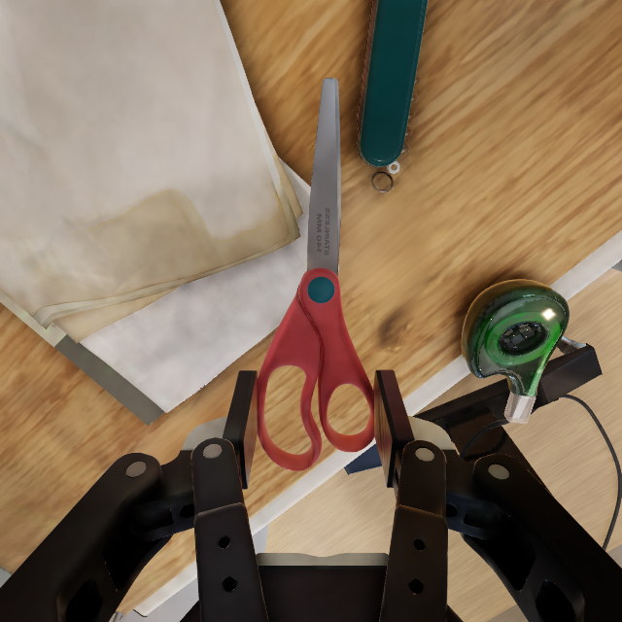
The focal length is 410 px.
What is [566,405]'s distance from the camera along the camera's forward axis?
3.527ft

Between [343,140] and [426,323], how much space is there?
104 millimetres

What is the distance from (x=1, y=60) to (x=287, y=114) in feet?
0.41

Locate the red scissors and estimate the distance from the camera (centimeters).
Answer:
(323, 350), 14.8 centimeters

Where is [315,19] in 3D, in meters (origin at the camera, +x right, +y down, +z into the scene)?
(0.002, -0.128, 0.180)

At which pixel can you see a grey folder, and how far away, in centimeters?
[115, 388], 23.2 centimeters

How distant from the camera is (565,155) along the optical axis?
0.647 ft

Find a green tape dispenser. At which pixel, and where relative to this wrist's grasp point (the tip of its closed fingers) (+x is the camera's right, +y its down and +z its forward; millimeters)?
[517,341], offset (106, -14, 53)

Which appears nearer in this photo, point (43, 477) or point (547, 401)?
point (43, 477)

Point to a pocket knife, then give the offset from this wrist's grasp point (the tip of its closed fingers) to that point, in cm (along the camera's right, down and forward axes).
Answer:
(391, 120), offset (3.3, -11.2, 1.7)

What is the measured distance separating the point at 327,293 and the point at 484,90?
13.0cm

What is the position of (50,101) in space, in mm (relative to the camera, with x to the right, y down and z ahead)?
(-116, -93, 183)

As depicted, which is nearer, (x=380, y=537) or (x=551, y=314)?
(x=551, y=314)

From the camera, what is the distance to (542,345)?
20.9 centimetres

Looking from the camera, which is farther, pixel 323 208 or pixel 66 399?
pixel 66 399

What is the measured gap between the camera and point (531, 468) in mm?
714

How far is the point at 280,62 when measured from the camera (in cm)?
18.6

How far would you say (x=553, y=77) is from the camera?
0.613 ft

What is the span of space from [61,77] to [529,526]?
0.24m

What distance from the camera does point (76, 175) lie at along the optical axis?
19.2 centimetres

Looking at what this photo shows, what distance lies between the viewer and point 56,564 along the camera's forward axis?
86mm
